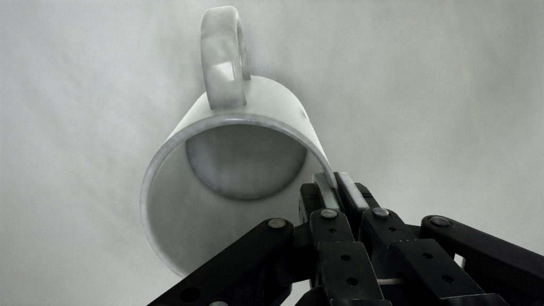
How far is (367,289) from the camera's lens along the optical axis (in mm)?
84

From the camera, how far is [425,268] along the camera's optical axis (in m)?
0.091

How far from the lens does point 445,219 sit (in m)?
0.123

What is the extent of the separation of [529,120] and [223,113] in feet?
0.803

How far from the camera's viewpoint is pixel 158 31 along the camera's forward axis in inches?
9.07

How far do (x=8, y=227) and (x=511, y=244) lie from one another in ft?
1.007

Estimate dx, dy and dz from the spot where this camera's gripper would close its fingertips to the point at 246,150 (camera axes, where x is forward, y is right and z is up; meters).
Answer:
(0.062, -0.042, 0.020)

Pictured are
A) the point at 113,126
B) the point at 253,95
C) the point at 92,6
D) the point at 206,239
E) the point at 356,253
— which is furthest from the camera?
the point at 113,126

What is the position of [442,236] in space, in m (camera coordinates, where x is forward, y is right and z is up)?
(0.114, 0.053, -0.026)

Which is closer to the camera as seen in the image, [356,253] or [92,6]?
[356,253]

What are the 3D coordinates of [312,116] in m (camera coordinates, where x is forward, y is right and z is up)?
(0.255, 0.028, 0.025)

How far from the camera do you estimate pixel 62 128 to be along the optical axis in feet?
0.805

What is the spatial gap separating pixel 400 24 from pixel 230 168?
0.145 m

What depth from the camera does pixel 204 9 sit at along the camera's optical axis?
0.228 metres

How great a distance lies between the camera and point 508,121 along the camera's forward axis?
0.877 ft

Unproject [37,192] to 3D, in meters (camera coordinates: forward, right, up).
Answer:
(0.258, -0.166, -0.028)

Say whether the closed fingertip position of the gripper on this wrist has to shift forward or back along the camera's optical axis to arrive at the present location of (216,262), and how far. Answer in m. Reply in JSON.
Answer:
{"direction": "back", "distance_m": 0.071}

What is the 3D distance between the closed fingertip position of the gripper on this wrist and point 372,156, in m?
0.110

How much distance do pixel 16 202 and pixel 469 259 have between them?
284 mm

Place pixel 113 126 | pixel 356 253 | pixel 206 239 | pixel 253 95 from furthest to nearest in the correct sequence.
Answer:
pixel 113 126
pixel 206 239
pixel 253 95
pixel 356 253

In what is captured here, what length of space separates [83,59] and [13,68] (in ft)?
0.145

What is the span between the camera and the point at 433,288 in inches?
3.32

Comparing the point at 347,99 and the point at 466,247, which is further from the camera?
the point at 347,99

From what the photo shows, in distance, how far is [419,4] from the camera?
23.7 cm

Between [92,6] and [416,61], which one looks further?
[416,61]

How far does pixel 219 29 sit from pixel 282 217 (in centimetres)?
11.2

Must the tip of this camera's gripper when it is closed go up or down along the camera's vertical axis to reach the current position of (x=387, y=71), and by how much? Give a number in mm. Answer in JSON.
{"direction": "up", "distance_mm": 74}
